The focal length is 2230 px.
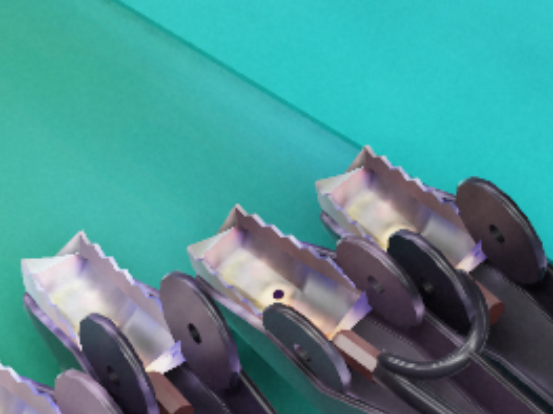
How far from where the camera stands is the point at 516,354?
48.7cm

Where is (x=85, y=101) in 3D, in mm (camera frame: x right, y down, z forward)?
(-47, -26, 554)

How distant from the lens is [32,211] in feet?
1.729

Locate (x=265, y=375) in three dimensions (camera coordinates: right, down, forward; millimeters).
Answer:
(-2, 37, 490)

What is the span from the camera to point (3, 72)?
562 mm

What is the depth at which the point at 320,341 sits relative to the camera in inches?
17.93

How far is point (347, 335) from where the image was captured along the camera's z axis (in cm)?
47.9

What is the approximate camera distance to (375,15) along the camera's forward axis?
22.43 inches

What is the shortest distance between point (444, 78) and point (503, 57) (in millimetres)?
17

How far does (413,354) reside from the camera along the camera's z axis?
48.4cm

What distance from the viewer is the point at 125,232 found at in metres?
0.522

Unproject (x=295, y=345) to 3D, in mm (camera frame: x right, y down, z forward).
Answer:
(4, 29, 468)

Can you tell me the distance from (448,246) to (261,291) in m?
0.043

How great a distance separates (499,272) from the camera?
50.1 cm
